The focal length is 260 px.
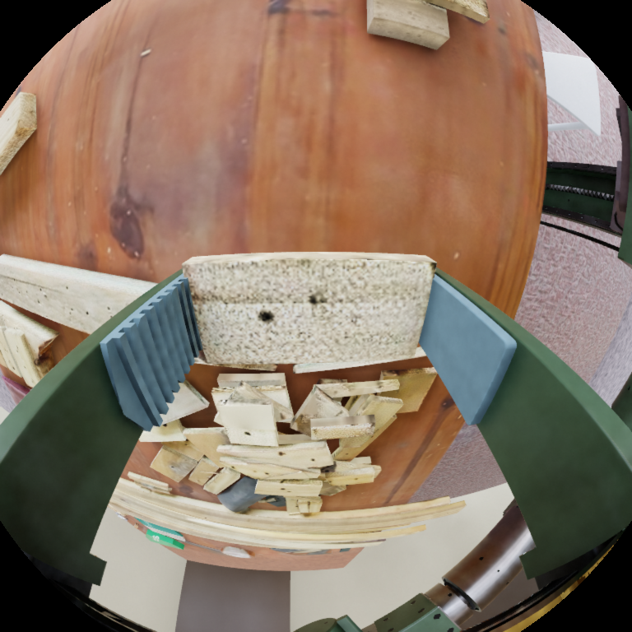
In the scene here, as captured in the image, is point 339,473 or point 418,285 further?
point 339,473

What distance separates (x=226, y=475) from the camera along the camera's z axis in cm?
26.2

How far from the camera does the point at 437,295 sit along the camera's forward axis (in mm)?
67

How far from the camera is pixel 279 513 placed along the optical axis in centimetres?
32.8

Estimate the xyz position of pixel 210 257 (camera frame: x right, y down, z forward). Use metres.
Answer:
(-0.031, -0.017, 0.071)

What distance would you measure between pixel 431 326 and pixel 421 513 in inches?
17.81

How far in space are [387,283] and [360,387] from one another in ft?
0.44

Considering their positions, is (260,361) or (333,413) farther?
(333,413)

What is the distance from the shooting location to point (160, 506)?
306 mm

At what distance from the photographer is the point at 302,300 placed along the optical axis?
2.82 inches

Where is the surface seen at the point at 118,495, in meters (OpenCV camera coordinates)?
(-0.357, 0.326, 0.291)

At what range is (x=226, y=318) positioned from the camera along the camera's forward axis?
0.07m

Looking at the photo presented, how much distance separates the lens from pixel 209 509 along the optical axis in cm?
31.4

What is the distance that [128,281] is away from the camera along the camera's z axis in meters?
0.15

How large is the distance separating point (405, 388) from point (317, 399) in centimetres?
7.6

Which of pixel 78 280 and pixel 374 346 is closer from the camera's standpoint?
pixel 374 346

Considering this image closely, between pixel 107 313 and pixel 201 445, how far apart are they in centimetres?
15.6
